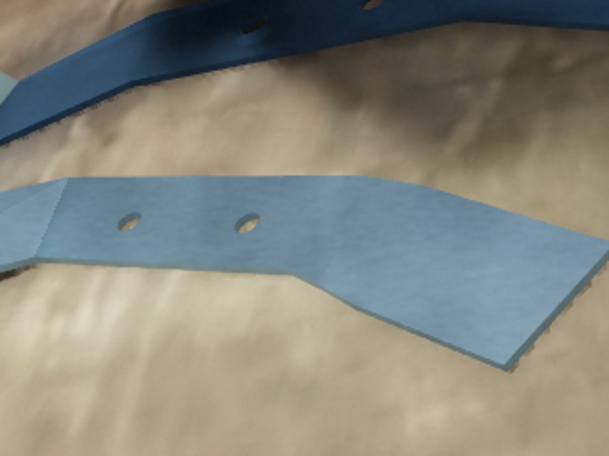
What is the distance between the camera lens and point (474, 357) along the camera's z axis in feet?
1.026

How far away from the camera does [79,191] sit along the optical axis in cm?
41.9

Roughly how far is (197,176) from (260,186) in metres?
0.022

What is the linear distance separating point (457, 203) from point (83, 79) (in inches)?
5.99

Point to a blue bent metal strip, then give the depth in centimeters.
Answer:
(210, 37), 45.0 centimeters

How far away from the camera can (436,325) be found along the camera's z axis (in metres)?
0.322

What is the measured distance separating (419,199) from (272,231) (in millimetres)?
36

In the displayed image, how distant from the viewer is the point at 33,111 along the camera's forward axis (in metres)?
0.462

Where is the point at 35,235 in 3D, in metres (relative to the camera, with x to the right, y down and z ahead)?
(-0.065, 0.002, 0.412)

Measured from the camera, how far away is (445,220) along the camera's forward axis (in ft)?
1.133

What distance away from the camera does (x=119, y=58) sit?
1.521ft

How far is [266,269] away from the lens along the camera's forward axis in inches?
14.22

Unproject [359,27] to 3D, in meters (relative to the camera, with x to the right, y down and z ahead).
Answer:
(0.014, -0.050, 0.419)

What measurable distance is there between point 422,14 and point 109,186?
3.46 inches

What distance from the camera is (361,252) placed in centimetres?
35.0
